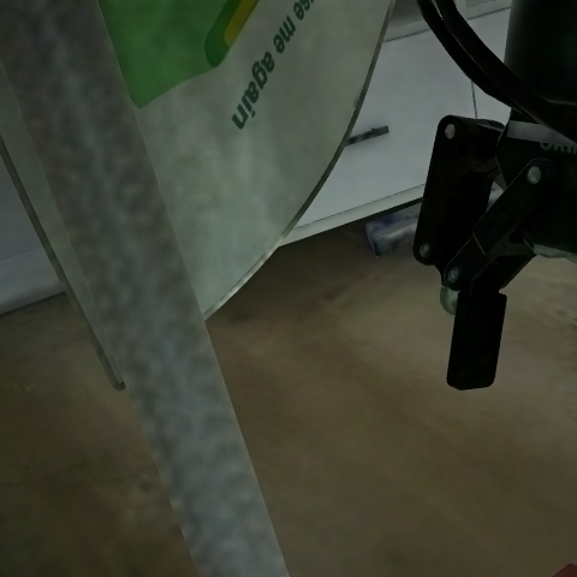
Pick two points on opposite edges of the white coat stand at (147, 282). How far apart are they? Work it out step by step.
True size ≈ 3.9 cm
Opposite edges: (93, 303), (186, 268)
Size in the image = √((186 − 93)² + (303 − 268)²) = 99 px
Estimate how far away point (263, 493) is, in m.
1.229
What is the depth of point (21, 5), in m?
0.346
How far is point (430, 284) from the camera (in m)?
1.712
